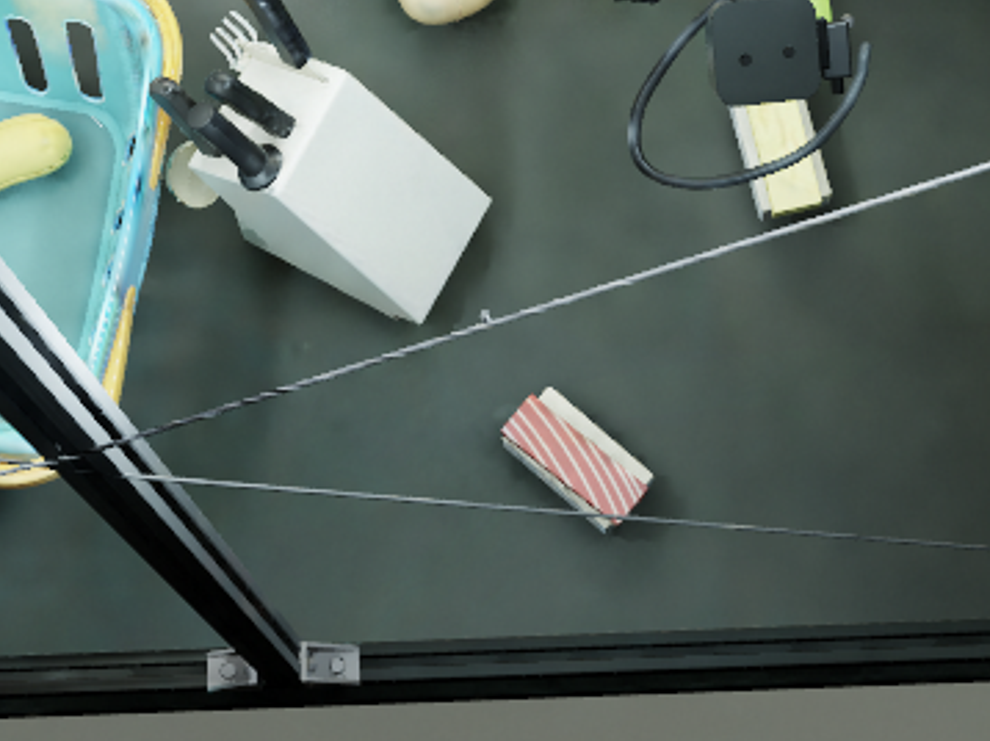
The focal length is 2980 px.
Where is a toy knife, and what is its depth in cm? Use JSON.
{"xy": [277, 31], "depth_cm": 140.2}
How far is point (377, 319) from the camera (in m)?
1.548
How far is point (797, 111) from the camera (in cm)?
152.5
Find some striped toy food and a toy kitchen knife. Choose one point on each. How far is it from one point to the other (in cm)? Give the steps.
Striped toy food: pixel (604, 474), depth ≈ 149.3 cm
Toy kitchen knife: pixel (255, 103), depth ≈ 140.7 cm
Difference in the image plane ≈ 24.5 cm
Depth difference = 149.3 − 140.7 = 8.6 cm
Distance = √(difference in the image plane² + depth difference²) = √(24.5² + 8.6²) = 26.0 cm
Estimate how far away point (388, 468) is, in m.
1.532
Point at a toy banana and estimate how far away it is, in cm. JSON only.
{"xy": [15, 158], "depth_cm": 154.1}
